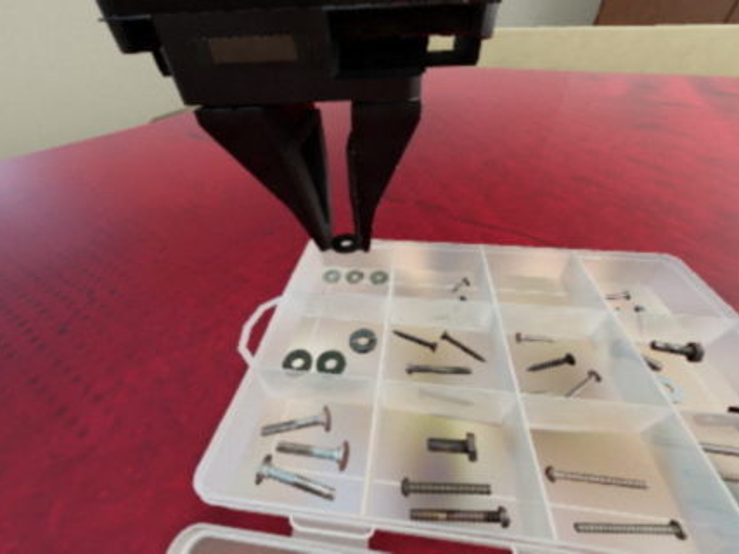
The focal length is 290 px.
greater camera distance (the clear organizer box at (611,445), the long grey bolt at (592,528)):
The clear organizer box
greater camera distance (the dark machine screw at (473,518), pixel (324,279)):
Pixel (324,279)
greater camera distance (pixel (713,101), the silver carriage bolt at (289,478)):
Pixel (713,101)
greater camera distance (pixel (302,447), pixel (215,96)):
Pixel (302,447)
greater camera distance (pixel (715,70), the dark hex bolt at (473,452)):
Pixel (715,70)
